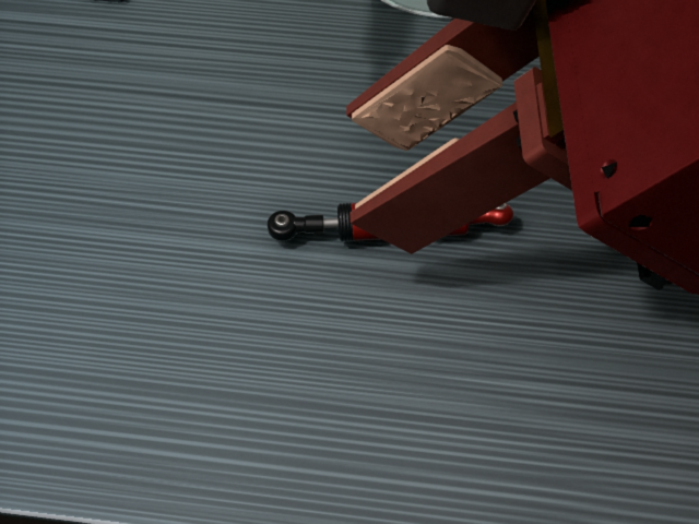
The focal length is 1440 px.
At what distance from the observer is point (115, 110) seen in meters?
0.466

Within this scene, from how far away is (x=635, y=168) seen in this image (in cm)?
30.1

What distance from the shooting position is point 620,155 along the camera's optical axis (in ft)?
1.001

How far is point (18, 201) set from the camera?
0.446 m

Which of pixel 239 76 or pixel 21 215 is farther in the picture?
pixel 239 76

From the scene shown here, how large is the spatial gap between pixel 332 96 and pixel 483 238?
7.3 cm

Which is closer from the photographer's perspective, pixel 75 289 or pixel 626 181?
pixel 626 181

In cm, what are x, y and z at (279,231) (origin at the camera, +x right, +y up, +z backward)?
(-2.1, 0.9, -42.6)

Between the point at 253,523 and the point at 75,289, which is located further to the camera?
the point at 75,289

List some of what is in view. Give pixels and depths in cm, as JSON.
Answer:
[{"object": "red shock absorber", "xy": [283, 231], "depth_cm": 42.6}]

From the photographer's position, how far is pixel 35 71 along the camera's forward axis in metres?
0.476

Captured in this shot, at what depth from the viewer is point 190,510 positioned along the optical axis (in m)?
0.387

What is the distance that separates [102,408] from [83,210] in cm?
7.0

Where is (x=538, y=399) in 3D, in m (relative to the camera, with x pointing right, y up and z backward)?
(0.053, -0.038, -0.402)

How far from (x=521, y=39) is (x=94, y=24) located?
16.8cm

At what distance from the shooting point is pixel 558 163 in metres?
0.333

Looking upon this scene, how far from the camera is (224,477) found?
392 millimetres

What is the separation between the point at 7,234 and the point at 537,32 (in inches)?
7.16
